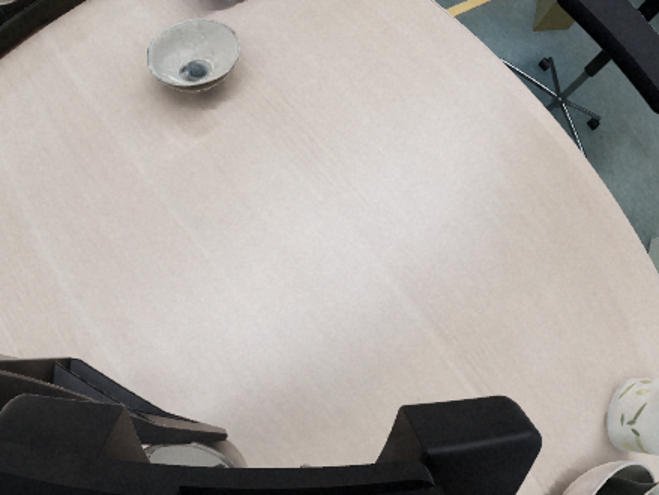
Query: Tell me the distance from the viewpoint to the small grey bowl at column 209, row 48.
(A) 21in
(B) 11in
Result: (B) 11in
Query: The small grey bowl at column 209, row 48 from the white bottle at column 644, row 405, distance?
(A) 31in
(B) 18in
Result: (B) 18in
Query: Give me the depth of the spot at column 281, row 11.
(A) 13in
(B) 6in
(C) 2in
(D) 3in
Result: (A) 13in
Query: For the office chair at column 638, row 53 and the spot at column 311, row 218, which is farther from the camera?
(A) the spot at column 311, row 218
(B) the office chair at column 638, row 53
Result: (B) the office chair at column 638, row 53
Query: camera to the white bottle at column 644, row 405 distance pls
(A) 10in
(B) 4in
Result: (A) 10in
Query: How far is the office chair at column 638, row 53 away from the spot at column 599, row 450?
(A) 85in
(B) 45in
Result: (B) 45in
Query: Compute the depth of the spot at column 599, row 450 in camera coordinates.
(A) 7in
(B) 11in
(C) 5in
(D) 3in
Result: (B) 11in
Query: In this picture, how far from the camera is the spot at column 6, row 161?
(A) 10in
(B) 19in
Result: (A) 10in
